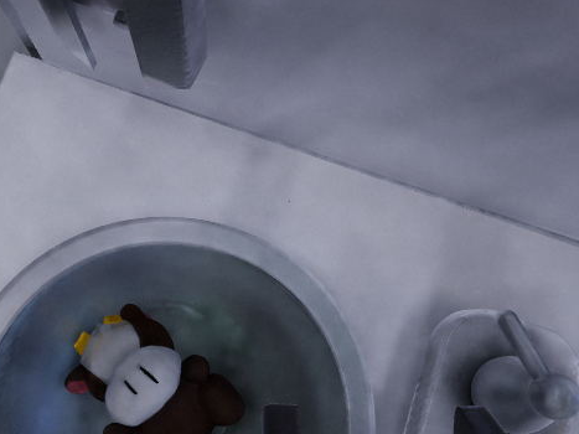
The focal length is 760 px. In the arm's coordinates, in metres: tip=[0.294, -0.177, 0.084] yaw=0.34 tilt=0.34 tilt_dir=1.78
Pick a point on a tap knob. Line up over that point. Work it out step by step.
Tap knob: at (525, 383)
Where the gripper would land: (288, 396)
Offset right in the picture ~ 0.070 m
Offset up in the picture ~ 0.010 m
Picture right, in the arm's axes = (cos(yaw), sin(yaw)) = (cos(0.34), sin(0.34)) = (0.943, 0.333)
Picture up, in the arm's axes = (-sin(yaw), cos(yaw)) = (-0.333, 0.943)
Move = offset right * picture right + offset up * picture up = 0.070 * (0.943, 0.333) + 0.010 * (-0.333, 0.943) = (0.063, 0.033) m
New position = tip + move = (0.294, -0.177) + (0.063, 0.033) = (0.357, -0.144) m
Length of the move = sqrt(0.063**2 + 0.033**2) = 0.071 m
Lined up to begin with (within 0.02 m)? 0.071 >= 0.02, so no
